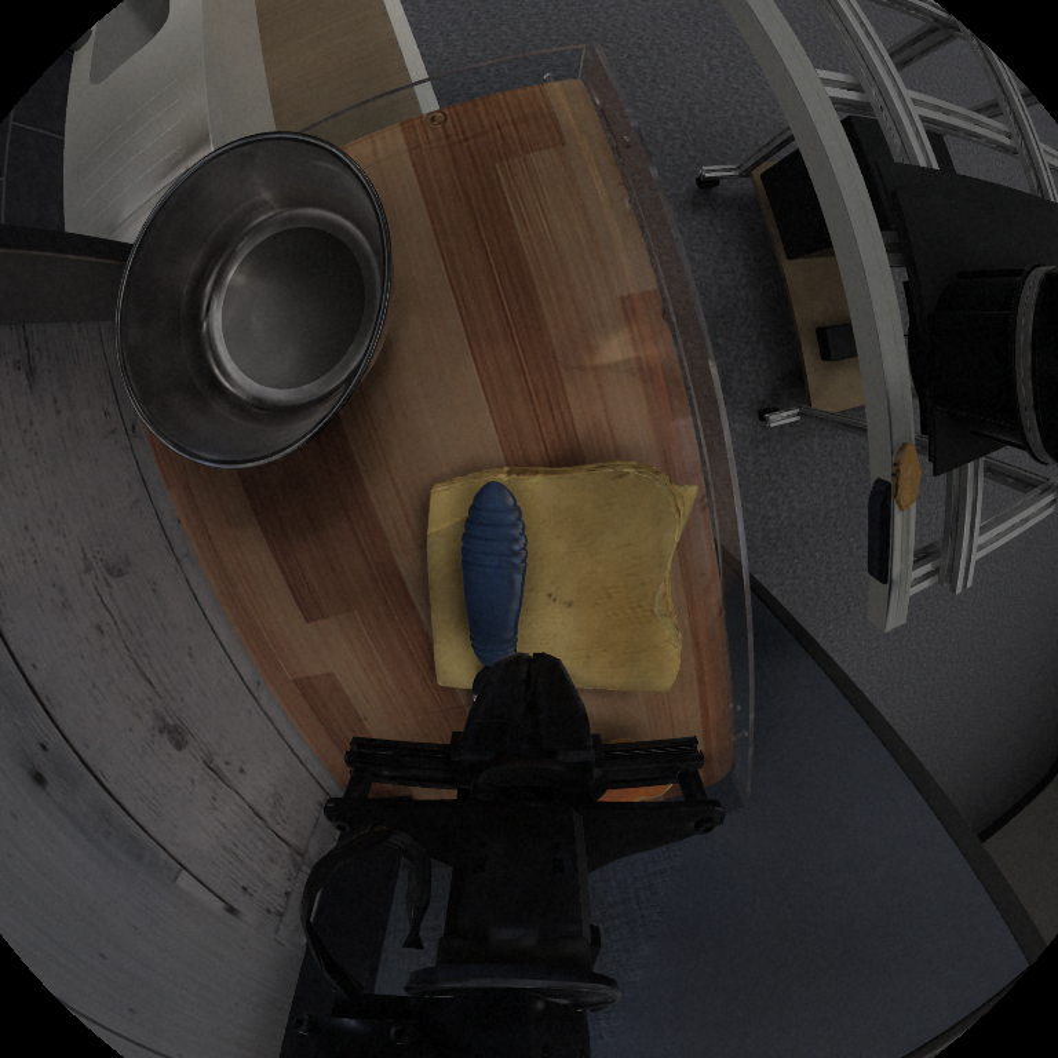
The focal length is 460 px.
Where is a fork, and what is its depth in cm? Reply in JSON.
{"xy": [492, 633], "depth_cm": 18.2}
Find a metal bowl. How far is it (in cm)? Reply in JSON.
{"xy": [287, 343], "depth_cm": 16.3}
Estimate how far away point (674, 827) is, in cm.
9.6
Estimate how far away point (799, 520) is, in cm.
83.5
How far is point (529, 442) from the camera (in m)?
0.181
